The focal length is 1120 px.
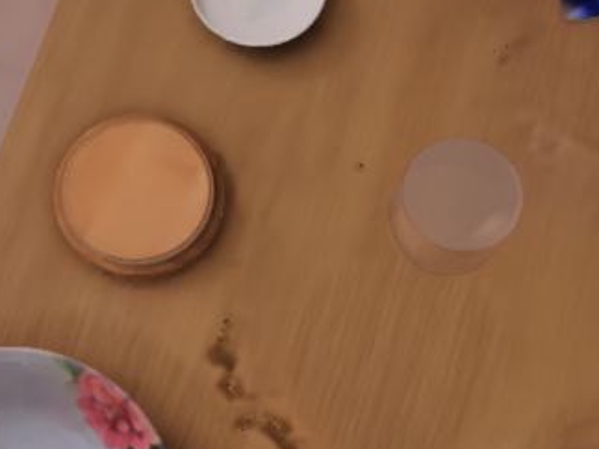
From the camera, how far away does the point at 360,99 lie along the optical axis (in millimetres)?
714

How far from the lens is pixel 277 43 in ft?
2.29

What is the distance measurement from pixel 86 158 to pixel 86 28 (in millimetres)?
97

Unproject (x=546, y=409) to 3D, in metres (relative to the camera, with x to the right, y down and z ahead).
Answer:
(0.145, 0.108, 0.674)

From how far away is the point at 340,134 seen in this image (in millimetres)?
709

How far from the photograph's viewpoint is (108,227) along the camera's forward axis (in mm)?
671

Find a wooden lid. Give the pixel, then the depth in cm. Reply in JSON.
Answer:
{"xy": [167, 201], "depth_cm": 67.6}

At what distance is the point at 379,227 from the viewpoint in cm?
69.6

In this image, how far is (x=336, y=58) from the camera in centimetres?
72.0

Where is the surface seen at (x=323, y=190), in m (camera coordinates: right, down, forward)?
(0.014, -0.022, 0.701)

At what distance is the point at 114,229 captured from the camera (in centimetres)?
67.1

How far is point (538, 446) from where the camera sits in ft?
2.20

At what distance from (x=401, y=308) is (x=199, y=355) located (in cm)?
12.5
